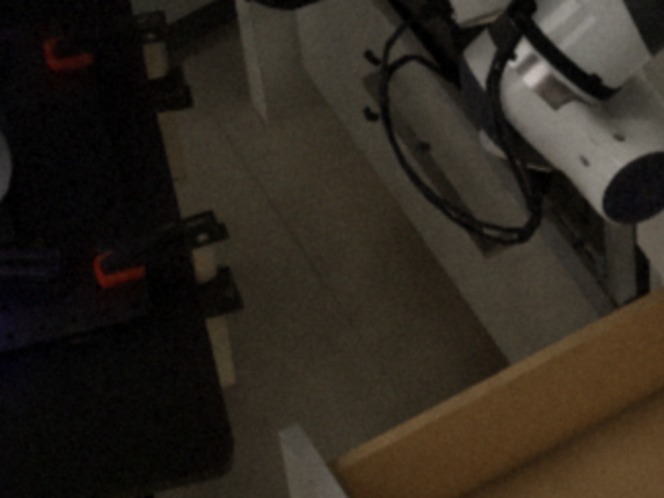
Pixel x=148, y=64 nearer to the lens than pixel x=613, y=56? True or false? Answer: false
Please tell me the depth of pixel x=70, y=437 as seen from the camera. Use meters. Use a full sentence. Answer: Pixel x=70, y=437 is at a depth of 3.15 m.
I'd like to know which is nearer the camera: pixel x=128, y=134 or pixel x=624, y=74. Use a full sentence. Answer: In this photo, of pixel x=128, y=134 and pixel x=624, y=74, the one closer to the camera is pixel x=624, y=74.
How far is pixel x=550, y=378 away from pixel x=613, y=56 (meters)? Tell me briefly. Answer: Straight-line distance, pixel x=550, y=378 to pixel x=613, y=56: 0.63 m.
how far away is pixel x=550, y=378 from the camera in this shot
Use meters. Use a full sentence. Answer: From where the picture was taken, pixel x=550, y=378 is about 3.40 m away.
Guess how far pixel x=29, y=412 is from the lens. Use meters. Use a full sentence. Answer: The distance between the lens and pixel x=29, y=412 is 3.17 m.
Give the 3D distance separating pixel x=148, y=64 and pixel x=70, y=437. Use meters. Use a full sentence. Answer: The actual distance between pixel x=148, y=64 and pixel x=70, y=437 is close to 0.37 m.
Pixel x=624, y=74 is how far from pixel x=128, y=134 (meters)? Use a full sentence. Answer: Pixel x=128, y=134 and pixel x=624, y=74 sit about 0.59 m from each other.
